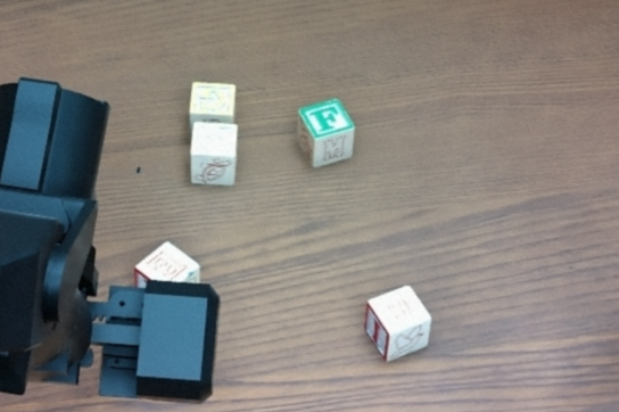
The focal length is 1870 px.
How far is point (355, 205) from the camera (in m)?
1.266
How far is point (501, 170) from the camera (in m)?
1.291
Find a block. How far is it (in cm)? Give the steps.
Location: (217, 142)
Endpoints: (211, 184), (215, 122)
Span in pixels = sqrt((215 - 211)**2 + (184 - 122)**2) = 62 px
Actual span ~ 4.2 cm
Distance = focal length * actual span / span in pixels = 1870 * 4.2 / 62 = 126.7 cm
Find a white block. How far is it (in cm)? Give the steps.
Location: (398, 329)
Endpoints: (386, 293), (409, 352)
Span in pixels = sqrt((409 - 386)**2 + (352 - 293)**2) = 63 px
Actual span ~ 4.0 cm
Distance = focal length * actual span / span in pixels = 1870 * 4.0 / 63 = 118.7 cm
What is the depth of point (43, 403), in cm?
115.0
